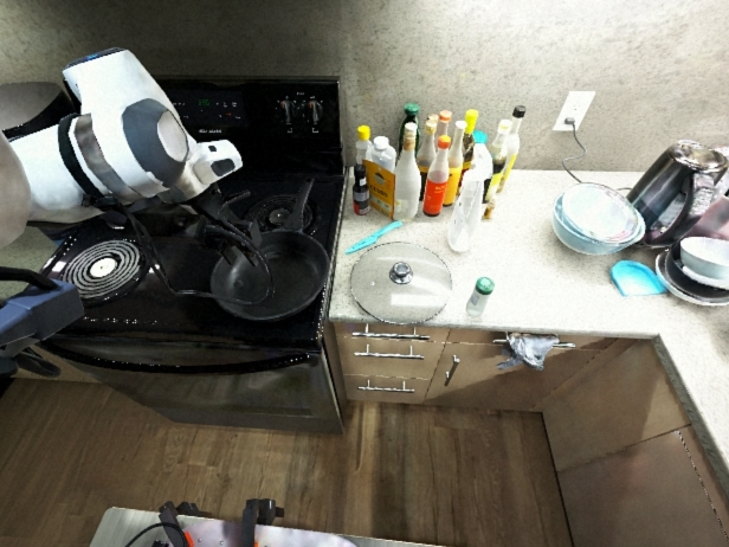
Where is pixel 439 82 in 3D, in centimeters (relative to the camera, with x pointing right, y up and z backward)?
(21.3, 54.4, -98.0)

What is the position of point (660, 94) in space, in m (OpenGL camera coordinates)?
(0.828, 0.501, -0.972)

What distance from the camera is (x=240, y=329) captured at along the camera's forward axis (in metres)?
0.767

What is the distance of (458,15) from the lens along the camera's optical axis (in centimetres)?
85.5

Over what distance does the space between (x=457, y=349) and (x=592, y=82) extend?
0.835 metres

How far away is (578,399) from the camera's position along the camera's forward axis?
46.08 inches

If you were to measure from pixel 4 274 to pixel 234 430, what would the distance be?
1617 mm

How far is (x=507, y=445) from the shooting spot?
57.23 inches

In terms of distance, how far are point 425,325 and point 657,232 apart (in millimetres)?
663

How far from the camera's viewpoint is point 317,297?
816 millimetres

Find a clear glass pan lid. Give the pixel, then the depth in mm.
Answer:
[421,282], 873 mm

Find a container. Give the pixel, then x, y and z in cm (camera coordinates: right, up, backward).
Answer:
(374,154), at (2.7, 32.9, -95.1)

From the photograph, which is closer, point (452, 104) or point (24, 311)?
point (24, 311)

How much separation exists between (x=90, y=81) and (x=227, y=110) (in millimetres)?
656

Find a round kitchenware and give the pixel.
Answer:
(702,280)

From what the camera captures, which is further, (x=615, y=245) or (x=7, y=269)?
(x=615, y=245)

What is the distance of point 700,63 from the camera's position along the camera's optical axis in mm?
908

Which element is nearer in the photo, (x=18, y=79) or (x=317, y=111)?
(x=317, y=111)

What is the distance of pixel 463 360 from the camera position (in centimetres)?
107.6

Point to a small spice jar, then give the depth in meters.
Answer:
[476,301], 0.794 meters

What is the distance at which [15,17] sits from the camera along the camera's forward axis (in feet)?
2.982
